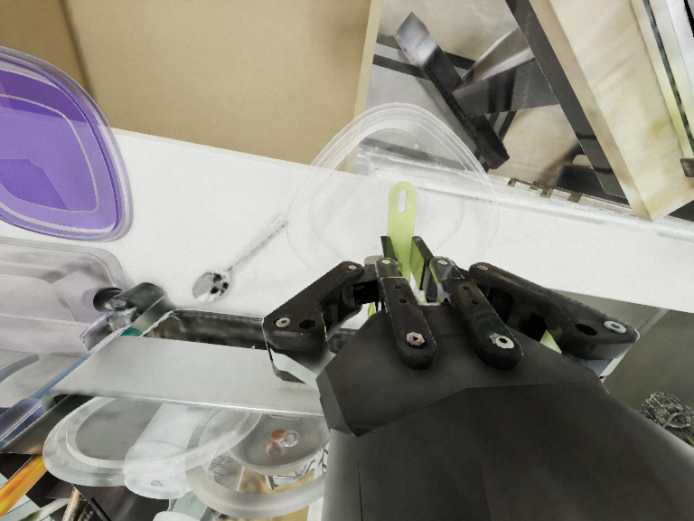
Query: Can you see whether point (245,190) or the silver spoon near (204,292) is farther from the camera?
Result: The silver spoon near (204,292).
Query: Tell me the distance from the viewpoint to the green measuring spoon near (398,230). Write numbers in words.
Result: Sixteen centimetres.
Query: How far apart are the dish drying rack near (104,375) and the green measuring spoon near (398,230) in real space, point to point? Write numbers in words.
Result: Twenty-nine centimetres.
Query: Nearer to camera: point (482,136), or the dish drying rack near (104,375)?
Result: The dish drying rack near (104,375).
